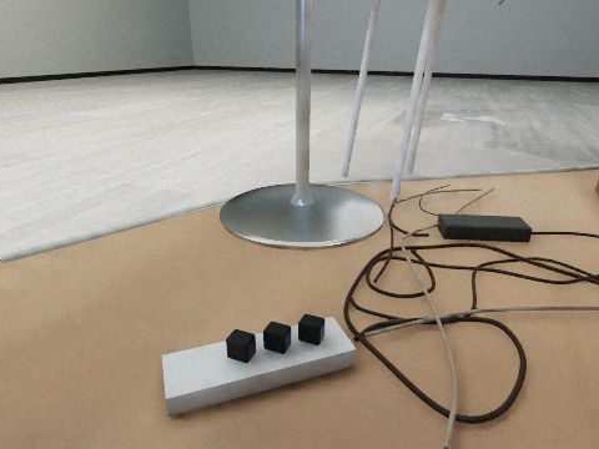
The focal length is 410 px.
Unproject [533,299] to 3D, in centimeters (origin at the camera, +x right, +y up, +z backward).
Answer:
(38.2, -12.3, -66.1)

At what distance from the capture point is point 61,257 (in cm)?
78.3

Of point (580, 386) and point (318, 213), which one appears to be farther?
point (318, 213)

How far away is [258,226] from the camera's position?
0.880 m

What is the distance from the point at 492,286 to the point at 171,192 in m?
0.828

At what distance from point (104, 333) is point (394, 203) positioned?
0.744 metres

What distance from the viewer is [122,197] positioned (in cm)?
108.0

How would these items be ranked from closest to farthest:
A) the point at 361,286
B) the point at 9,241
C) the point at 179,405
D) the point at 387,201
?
the point at 179,405 < the point at 361,286 < the point at 9,241 < the point at 387,201

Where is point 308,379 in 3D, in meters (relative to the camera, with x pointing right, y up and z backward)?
(0.012, -0.192, -0.500)

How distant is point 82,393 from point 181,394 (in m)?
0.133

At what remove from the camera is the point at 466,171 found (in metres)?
1.327

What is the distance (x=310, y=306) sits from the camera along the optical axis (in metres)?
0.642

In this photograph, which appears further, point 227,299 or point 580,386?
point 227,299

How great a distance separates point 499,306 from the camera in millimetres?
644

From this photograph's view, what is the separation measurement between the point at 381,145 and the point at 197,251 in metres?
1.084

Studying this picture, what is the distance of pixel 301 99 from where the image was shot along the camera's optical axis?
0.875m

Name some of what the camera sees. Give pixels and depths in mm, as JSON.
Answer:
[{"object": "power strip", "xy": [262, 354], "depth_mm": 497}, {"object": "power brick", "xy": [469, 231], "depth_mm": 850}]

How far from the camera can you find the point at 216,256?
79.1 centimetres
